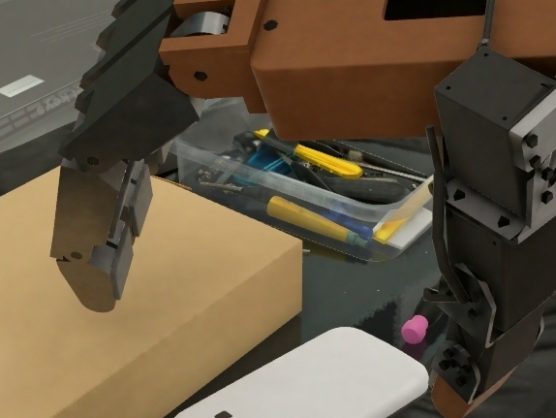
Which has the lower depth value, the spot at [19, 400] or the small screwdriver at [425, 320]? The spot at [19, 400]
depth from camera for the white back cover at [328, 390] 24.7 in
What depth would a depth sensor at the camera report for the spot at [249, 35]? 17.8 in
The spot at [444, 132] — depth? 16.4 in
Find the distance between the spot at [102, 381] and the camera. 22.8 in
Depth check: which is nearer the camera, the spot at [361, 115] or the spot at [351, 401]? The spot at [361, 115]
